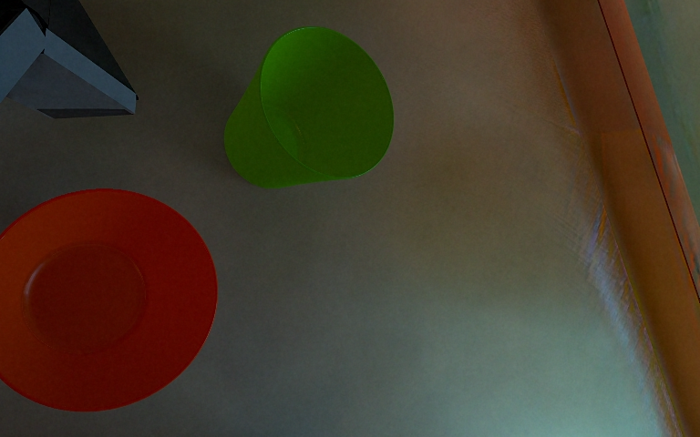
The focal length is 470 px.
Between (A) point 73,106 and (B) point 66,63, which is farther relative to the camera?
(A) point 73,106

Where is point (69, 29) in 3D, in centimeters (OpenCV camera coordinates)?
(-6.7, -4.5, 11.3)

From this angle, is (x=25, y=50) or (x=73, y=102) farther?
(x=73, y=102)

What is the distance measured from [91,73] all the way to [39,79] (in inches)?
0.46

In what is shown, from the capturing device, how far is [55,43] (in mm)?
107

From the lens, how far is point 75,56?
0.114 meters

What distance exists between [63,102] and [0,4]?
0.104 ft

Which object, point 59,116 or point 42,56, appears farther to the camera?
point 59,116

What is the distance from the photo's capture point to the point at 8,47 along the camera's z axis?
0.094 metres

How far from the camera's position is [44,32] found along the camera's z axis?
105 millimetres

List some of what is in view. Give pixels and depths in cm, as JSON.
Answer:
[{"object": "green plastic cup", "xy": [339, 117], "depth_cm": 29.1}]

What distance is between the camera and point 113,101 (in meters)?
0.130

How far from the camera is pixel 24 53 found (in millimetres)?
98

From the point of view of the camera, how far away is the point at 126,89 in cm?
13.5

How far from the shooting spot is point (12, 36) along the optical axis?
0.095 metres

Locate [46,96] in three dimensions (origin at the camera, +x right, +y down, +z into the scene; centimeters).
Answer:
(-8.1, -3.3, 12.7)

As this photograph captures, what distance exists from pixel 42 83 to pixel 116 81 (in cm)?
1.8
